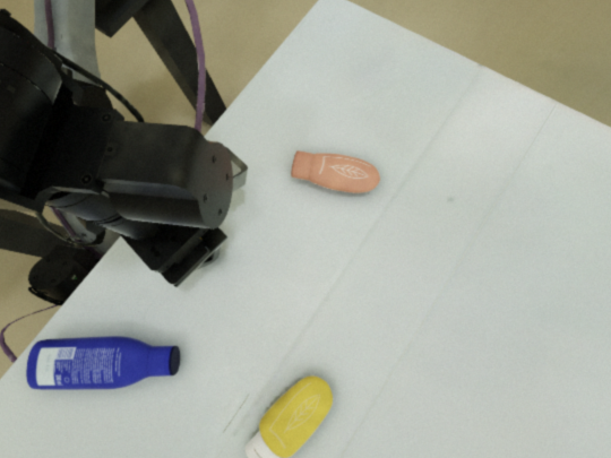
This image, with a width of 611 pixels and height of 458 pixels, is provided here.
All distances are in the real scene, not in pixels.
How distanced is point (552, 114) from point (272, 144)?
0.350 metres

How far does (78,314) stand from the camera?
0.395 metres

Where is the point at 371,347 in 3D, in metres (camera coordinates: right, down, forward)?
(0.071, 0.127, 0.357)

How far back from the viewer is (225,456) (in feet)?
1.124

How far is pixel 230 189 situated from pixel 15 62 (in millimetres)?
128

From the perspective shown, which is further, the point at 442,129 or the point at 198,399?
the point at 442,129

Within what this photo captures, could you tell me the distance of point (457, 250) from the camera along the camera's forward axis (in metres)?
0.376

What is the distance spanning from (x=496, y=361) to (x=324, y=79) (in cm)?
39.4

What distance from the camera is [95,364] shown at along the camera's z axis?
345 mm

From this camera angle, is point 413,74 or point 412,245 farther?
point 413,74

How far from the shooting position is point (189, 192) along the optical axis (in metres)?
0.185

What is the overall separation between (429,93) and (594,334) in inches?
12.94

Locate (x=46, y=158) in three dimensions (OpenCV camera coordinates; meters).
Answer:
(-0.144, -0.039, 0.188)

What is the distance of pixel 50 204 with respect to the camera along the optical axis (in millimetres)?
210

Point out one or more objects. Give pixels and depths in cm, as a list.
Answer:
- blue bottle [58,361]: 34.9 cm
- yellow bottle [298,422]: 31.9 cm
- orange-brown bottle [327,172]: 38.5 cm

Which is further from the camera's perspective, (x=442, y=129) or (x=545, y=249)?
(x=442, y=129)

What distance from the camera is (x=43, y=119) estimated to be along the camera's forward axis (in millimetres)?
174

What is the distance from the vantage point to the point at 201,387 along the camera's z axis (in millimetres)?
362
